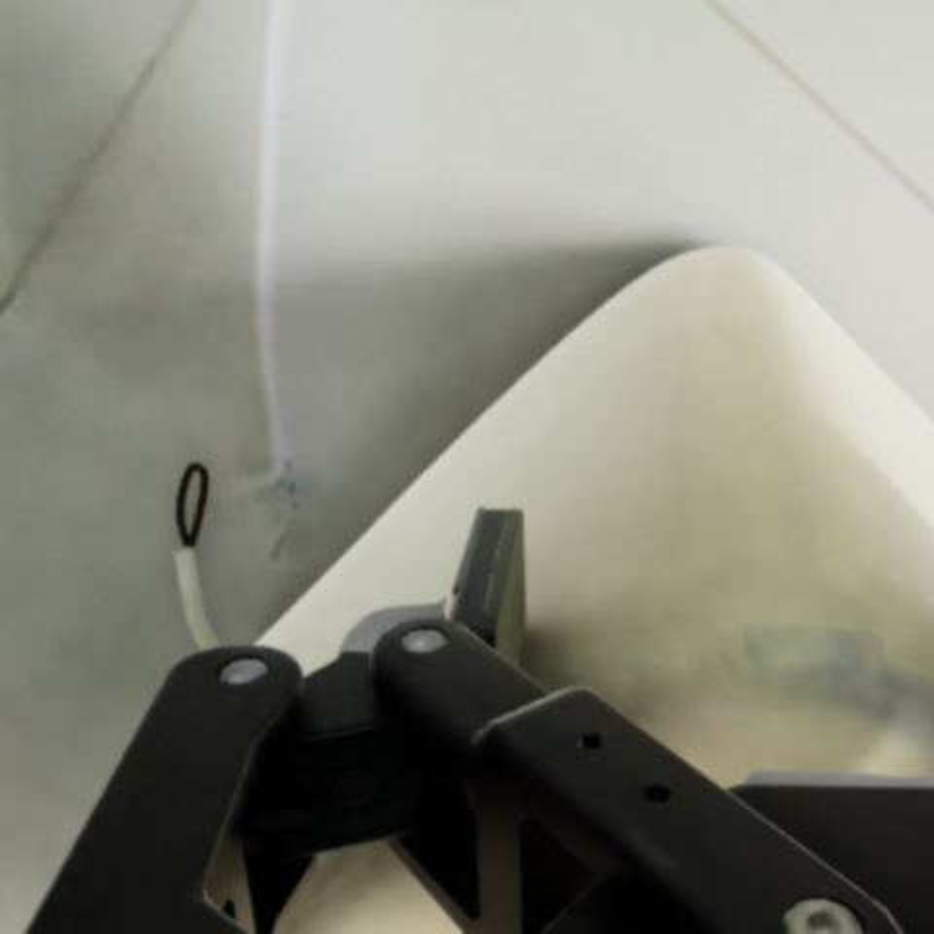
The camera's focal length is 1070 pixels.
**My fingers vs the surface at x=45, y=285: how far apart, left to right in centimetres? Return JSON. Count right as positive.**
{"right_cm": -27.9}

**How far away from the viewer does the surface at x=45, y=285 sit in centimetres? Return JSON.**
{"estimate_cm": 45.9}

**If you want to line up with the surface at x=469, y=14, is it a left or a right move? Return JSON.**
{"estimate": "left"}

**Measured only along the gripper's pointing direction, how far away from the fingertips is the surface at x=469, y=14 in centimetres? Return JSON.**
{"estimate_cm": 28.8}

